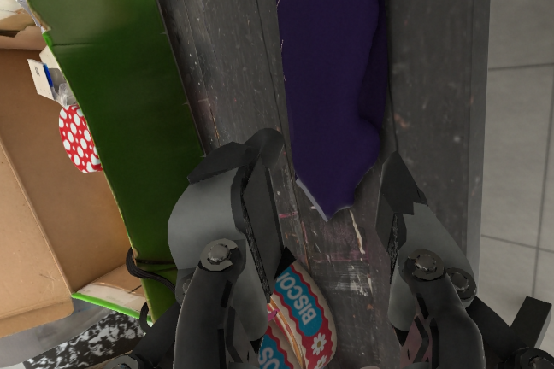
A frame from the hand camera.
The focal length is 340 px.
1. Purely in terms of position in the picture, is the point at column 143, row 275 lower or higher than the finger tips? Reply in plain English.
In the picture, the point at column 143, row 275 appears lower than the finger tips.
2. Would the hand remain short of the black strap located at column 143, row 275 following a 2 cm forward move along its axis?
yep
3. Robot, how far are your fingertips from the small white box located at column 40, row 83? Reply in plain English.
About 33.2 cm from the small white box located at column 40, row 83.
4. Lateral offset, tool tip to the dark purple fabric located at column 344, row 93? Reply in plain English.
About 1.0 cm to the right, I think.
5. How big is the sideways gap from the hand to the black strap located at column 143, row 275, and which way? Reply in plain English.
It's 15.8 cm to the left.
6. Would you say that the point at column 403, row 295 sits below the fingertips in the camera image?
Yep.
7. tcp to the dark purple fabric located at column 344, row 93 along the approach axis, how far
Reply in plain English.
About 8.7 cm.
